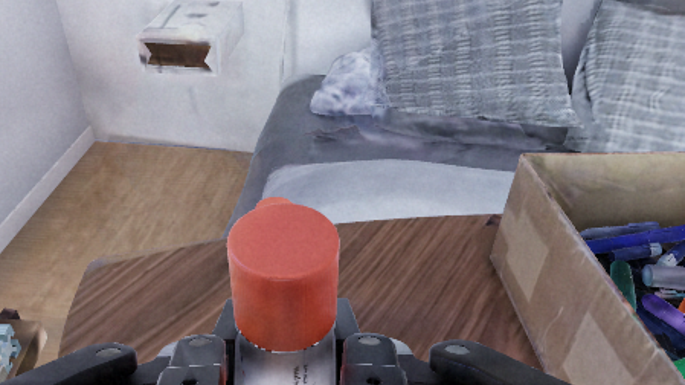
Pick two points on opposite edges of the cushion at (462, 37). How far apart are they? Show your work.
True size: about 48.7 cm
Opposite edges: (370, 32), (561, 43)
Size in the image = sqrt((561 - 370)^2 + (43 - 32)^2) = 191 px
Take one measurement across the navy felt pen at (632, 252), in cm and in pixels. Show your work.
True size: about 4.3 cm
Opposite edges: (608, 257), (661, 248)
Size in the image = sqrt((661 - 608)^2 + (257 - 248)^2) = 54 px
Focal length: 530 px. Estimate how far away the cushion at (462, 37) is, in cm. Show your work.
Depth = focal length * true size / size in the image = 530 * 48.7 / 191 = 135.1 cm
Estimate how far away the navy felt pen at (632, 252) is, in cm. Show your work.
Depth = focal length * true size / size in the image = 530 * 4.3 / 54 = 42.2 cm
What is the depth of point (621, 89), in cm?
140.0
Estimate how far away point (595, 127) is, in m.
1.42
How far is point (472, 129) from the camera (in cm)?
144.9
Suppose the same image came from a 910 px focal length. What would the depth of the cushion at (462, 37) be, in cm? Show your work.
Depth = focal length * true size / size in the image = 910 * 48.7 / 191 = 232.0 cm
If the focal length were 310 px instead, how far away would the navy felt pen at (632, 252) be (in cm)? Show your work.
Depth = focal length * true size / size in the image = 310 * 4.3 / 54 = 24.7 cm
